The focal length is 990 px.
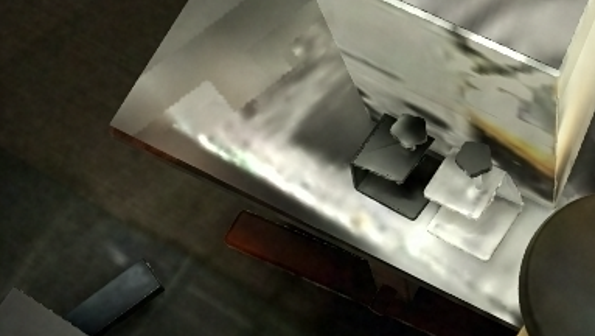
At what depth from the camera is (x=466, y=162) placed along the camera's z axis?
1084mm

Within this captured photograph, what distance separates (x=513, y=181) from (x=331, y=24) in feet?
1.032

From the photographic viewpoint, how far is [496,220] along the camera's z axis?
47.09 inches

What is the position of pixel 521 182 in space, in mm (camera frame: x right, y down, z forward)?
(265, 18, 1163)

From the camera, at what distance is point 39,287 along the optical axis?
195.6cm

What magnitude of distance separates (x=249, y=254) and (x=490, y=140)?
2.920 feet

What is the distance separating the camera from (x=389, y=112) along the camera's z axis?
3.920 ft

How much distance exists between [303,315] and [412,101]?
0.835 metres

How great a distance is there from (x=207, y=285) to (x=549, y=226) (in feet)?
3.265

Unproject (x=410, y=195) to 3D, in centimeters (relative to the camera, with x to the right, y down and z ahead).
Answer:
(14.1, 3.4, 122.3)

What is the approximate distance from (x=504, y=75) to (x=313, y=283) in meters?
1.045

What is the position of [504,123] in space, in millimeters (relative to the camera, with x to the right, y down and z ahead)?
(212, -45, 1004)

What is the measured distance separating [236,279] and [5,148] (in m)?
0.583

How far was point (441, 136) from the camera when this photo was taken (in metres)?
1.164

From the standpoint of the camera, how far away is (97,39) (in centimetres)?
214.4

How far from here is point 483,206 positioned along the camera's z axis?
1.141 m

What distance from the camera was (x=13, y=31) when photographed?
2.185 m

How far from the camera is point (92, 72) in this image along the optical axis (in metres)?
2.116
